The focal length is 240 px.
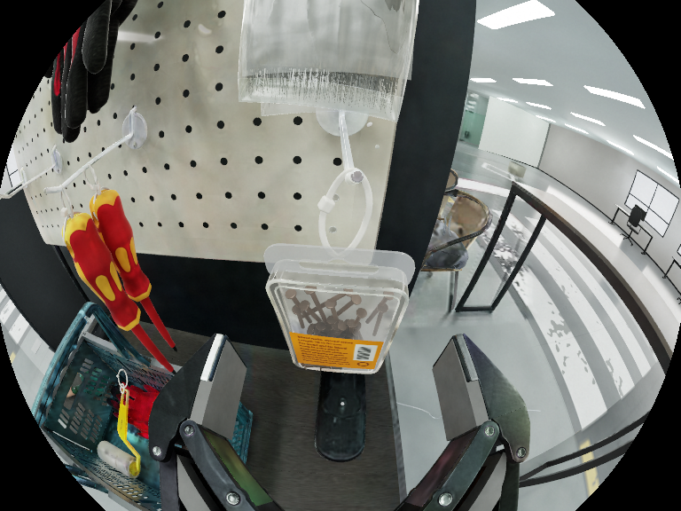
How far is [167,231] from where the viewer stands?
7.68 inches

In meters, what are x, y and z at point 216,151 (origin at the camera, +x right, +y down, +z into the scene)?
(-0.094, -0.079, 0.152)

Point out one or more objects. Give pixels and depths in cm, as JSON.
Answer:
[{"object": "white paint roller", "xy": [124, 419], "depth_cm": 20.2}, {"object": "clear pack", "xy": [349, 319], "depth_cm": 11.2}]

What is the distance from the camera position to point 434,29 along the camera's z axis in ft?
0.401

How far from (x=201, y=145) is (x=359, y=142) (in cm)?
12.0

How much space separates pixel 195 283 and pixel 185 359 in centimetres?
18.8

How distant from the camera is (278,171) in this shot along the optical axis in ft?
0.544

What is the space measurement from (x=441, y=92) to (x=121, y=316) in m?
0.317

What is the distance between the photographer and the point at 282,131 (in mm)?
147

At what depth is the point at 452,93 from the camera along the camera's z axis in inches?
6.10

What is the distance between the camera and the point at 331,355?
0.440ft

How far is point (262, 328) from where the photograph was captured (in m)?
0.377

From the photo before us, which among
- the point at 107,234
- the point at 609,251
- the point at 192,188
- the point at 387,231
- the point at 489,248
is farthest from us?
the point at 489,248

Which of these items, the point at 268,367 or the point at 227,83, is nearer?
the point at 227,83

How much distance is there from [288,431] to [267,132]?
395mm

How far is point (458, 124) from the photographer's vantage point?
171 millimetres

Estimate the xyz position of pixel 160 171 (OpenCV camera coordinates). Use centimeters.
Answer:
(-15.7, -7.3, 15.7)

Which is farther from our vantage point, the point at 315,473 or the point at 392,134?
the point at 315,473
